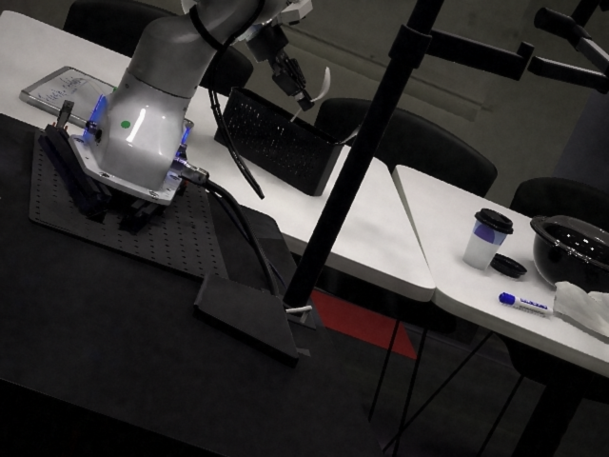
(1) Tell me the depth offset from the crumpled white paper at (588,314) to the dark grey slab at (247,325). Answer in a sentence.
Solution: Depth difference is -0.97 m.
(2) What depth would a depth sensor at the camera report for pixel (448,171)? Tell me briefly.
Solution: Estimated at 4.29 m.
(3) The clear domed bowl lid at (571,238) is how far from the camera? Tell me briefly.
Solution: 3.55 m from the camera.
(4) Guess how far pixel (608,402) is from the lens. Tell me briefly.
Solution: 4.06 m, roughly.
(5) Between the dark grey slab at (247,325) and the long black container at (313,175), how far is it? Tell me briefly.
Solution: About 1.04 m apart.
